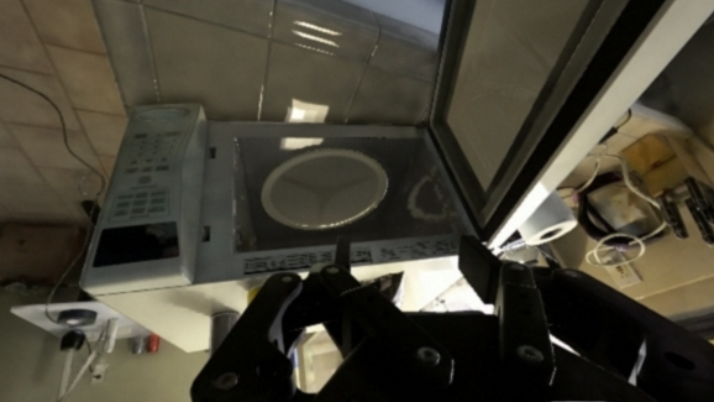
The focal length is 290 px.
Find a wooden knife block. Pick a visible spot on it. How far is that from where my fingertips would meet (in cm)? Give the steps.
Where the fingertips would meet: at (403, 247), depth ≈ 17.2 cm
Wooden knife block: at (662, 175), depth ≈ 74.9 cm
Forward = object depth - fingertip depth = 74.9 - 17.2 = 57.7 cm
Right of the fingertips ≈ 77.6 cm
Down from the fingertips ≈ -13.8 cm
Distance = sqrt(forward^2 + right^2 + down^2) = sqrt(57.7^2 + 77.6^2 + (-13.8)^2) = 97.7 cm
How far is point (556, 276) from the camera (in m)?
0.115
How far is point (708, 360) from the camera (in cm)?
7.4
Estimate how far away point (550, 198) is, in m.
0.465
